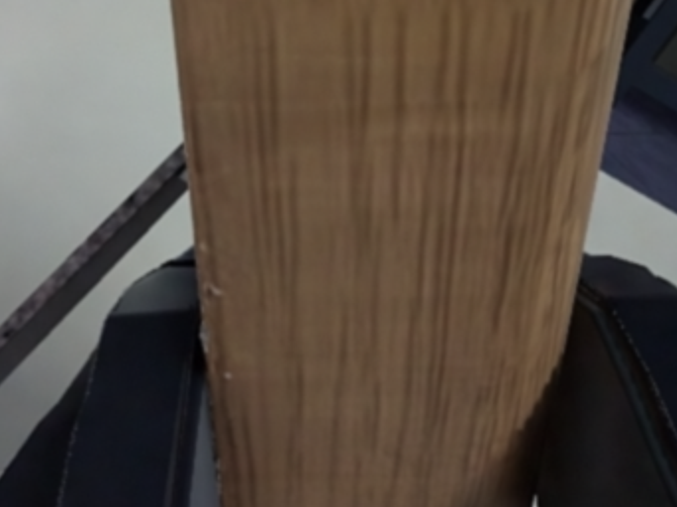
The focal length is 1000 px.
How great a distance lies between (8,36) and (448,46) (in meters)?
0.334

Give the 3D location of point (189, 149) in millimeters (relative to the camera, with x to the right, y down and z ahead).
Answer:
(-9, -6, 59)

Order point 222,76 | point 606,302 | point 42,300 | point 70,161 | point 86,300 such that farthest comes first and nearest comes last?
point 70,161 → point 86,300 → point 42,300 → point 606,302 → point 222,76

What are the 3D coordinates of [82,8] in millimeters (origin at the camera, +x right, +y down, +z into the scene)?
(-105, -100, 399)

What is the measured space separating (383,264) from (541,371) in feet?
0.059

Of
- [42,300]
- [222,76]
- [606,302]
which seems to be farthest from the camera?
[42,300]

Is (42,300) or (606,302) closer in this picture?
(606,302)

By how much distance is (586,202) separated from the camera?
0.069 meters

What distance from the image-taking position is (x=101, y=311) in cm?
27.6

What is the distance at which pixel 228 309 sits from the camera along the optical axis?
68 mm

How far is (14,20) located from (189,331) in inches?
12.89

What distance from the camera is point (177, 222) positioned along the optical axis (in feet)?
1.060

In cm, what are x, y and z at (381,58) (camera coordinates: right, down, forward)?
(0.2, -1.1, 5.6)

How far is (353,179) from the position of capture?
0.061 meters

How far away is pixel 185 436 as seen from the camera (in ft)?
0.218

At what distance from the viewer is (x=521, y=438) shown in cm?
8.0

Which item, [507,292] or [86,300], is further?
[86,300]

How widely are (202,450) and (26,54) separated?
315 millimetres

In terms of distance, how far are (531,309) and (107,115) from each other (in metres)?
0.300

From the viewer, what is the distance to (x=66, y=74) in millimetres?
357

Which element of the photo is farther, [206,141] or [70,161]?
[70,161]

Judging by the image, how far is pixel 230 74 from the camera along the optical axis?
56 mm
